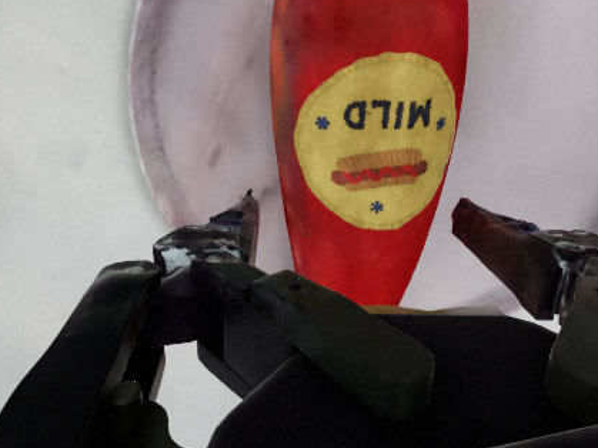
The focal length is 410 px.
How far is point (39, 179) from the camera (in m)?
0.234
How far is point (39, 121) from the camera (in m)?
0.224
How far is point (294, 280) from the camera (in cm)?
8.0
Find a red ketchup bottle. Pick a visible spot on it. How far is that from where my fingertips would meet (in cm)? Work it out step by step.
Where the fingertips would meet: pixel (351, 200), depth ≈ 19.8 cm
Red ketchup bottle: pixel (353, 160), depth ≈ 14.1 cm
Forward = object depth − fingertip depth = 14.1 − 19.8 = -5.7 cm
Right of the fingertips ≈ -0.8 cm
Down from the fingertips ≈ -1.4 cm
Distance = √(forward² + right² + down²) = √((-5.7)² + (-0.8)² + (-1.4)²) = 5.9 cm
